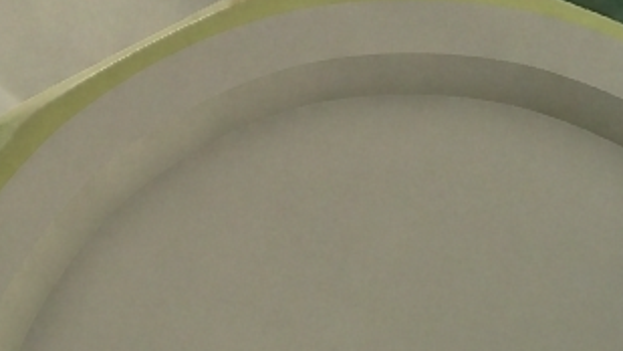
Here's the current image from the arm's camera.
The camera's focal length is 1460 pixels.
(1) Is the spot at x=174, y=35 at less than 0.05 metres from the camera? (Y/N)
Solution: N
(2) Is the spot at x=329, y=226 at less than 0.06 metres from the camera? (Y/N)
Solution: N
(3) Is the spot at x=426, y=194 at less than 0.1 metres from the camera? (Y/N)
Solution: Y
(4) Is the spot at x=208, y=315 at less than 0.2 metres from the camera? (Y/N)
Solution: Y
(5) Is the spot at x=438, y=59 at less than 0.058 metres from the camera? (Y/N)
Solution: N
(6) Is the spot at x=505, y=349 at less than 0.037 metres from the camera? (Y/N)
Solution: N
(7) how far is it the spot at x=208, y=315 to the spot at x=426, y=194
Solution: Straight line: 0.014 metres.
(8) Where along the depth axis is the spot at x=456, y=35, counting from the camera?
Solution: The camera is 0.085 metres from the spot at x=456, y=35.
